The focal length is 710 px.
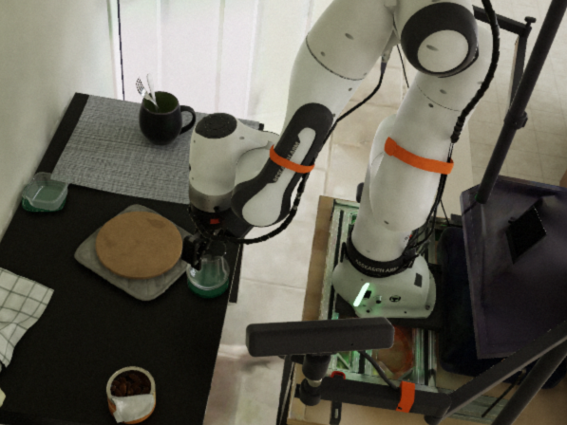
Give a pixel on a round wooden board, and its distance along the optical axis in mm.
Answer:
(152,233), 1570 mm

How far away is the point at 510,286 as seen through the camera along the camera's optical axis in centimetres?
144.4

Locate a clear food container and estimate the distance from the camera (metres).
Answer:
(50, 194), 1.636 metres

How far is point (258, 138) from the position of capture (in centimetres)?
122.7

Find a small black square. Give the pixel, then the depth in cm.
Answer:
(526, 241), 149.5 cm

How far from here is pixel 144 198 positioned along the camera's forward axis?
1.669m

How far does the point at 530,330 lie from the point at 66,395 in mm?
888

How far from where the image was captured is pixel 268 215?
3.869 feet

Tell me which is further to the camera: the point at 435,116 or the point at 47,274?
the point at 47,274

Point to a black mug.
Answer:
[170, 126]

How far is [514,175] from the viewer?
300.1cm

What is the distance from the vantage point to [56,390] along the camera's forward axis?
4.327 feet

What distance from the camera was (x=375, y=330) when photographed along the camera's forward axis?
81.4cm

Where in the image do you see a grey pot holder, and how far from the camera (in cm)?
(91, 259), 151.5 cm

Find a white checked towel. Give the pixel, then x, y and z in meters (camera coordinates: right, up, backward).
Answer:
[9, 308], at (-0.540, -0.190, -1.407)

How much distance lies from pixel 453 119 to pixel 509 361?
1.270 feet

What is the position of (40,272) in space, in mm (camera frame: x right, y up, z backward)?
(-507, -126, -1494)

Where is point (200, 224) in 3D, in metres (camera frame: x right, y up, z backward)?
(-0.151, -0.022, -1.313)

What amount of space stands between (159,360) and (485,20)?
3.409 ft

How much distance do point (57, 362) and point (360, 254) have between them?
0.617 m

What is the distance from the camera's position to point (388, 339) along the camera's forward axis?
82.0cm

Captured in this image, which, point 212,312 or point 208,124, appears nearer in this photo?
point 208,124

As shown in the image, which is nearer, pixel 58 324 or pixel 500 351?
pixel 500 351
